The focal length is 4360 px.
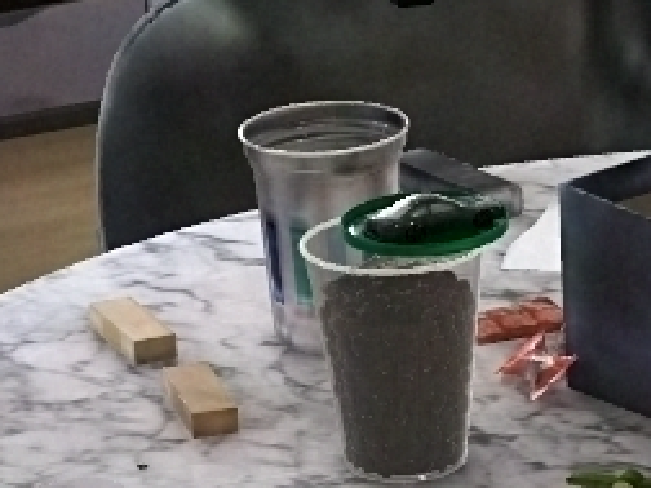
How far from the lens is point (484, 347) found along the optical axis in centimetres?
243.6

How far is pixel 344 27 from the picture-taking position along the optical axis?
3.033 metres

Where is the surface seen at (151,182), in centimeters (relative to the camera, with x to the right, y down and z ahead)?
(-12.3, -4.4, 307.7)

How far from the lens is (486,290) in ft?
8.288

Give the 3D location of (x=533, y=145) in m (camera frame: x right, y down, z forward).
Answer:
(0.149, -0.070, 3.111)

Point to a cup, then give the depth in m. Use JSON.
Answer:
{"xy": [412, 414], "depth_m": 2.231}

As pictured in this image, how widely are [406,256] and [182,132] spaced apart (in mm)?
865

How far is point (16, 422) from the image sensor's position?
2.366m

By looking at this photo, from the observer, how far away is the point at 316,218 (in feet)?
7.888

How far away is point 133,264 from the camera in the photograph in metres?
2.606

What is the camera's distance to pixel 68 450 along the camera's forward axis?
2.321 metres

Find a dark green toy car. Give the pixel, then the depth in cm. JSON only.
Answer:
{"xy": [414, 223], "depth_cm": 221.7}

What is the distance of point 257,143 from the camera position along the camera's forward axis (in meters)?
2.452
